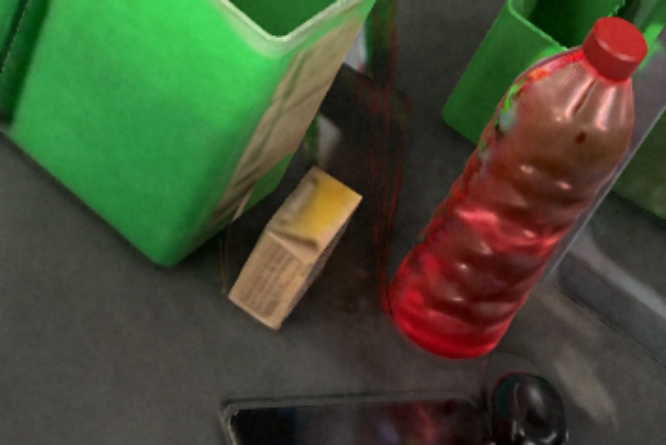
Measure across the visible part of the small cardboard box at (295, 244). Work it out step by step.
Real size ≈ 9.6 cm
Edge pixels: (250, 315), (337, 180)
Apparent size = √((337 - 250)² + (315 - 180)²) = 161 px
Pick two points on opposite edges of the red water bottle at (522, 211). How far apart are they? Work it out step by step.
Real size ≈ 6.9 cm
Edge pixels: (463, 172), (562, 238)
Apparent size = √((562 - 463)² + (238 - 172)²) = 119 px
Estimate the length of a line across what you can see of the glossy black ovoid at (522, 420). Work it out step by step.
Real size ≈ 4.7 cm
Edge pixels: (490, 420), (566, 420)
Apparent size = 566 - 490 = 76 px
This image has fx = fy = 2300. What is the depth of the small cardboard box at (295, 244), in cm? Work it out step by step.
Distance from the camera = focal length · real size / apparent size = 2300 · 9.6 / 161 = 137.1 cm
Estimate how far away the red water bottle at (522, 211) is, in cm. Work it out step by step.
Distance from the camera = focal length · real size / apparent size = 2300 · 6.9 / 119 = 133.4 cm
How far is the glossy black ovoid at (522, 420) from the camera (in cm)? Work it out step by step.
Distance from the camera = focal length · real size / apparent size = 2300 · 4.7 / 76 = 142.2 cm
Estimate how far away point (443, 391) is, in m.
1.404
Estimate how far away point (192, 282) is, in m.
1.373
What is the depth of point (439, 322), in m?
1.387
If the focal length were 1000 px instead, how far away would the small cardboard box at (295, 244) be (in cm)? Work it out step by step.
Distance from the camera = focal length · real size / apparent size = 1000 · 9.6 / 161 = 59.6 cm
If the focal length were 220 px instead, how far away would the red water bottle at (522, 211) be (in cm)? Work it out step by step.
Distance from the camera = focal length · real size / apparent size = 220 · 6.9 / 119 = 12.8 cm
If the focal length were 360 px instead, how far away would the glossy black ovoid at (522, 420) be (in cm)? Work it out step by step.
Distance from the camera = focal length · real size / apparent size = 360 · 4.7 / 76 = 22.3 cm
